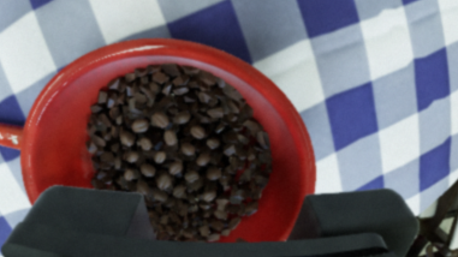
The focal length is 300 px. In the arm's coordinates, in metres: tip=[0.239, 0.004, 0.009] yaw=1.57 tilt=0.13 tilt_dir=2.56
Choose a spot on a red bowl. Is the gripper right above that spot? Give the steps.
Red bowl: at (71, 162)
Spot straight below the gripper: (211, 197)
Error right in the image ≈ -0.091 m
Error up in the image ≈ 0.025 m
Image right, in the arm's axes = (cos(yaw), sin(yaw)) = (cos(1.57), sin(1.57)) = (0.001, 1.000)
Image up, in the arm's axes = (-sin(yaw), cos(yaw)) = (-1.000, 0.001)
Move = error right × image right + error up × image up = -0.091 × (0.001, 1.000) + 0.025 × (-1.000, 0.001) = (-0.025, -0.091) m
New position = tip + move = (0.239, 0.004) + (-0.025, -0.091) = (0.214, -0.087) m
Distance to move = √((-0.025)² + (-0.091)²) = 0.094 m
Lined up (within 0.02 m)? 0.094 ≥ 0.02, so no
